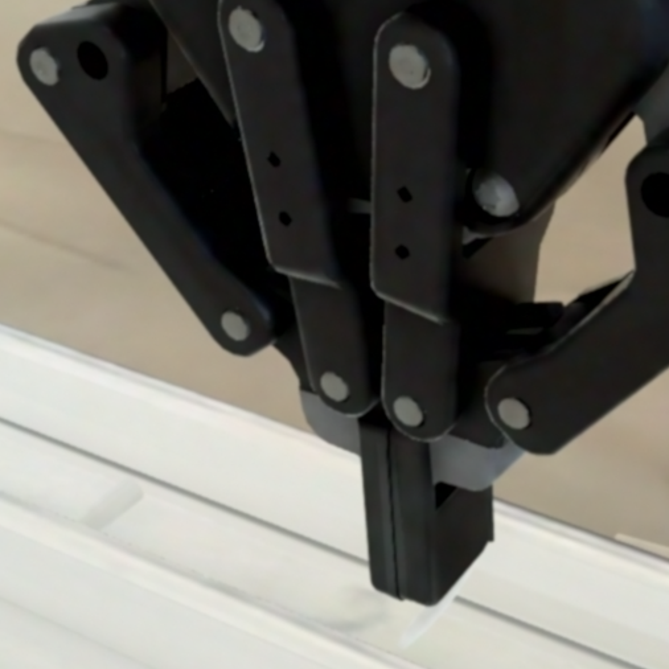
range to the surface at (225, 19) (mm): 200
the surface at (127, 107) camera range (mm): 226
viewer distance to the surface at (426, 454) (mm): 231
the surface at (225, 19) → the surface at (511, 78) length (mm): 40
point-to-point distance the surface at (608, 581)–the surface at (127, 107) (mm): 120
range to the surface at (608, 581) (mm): 268
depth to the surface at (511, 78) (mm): 185
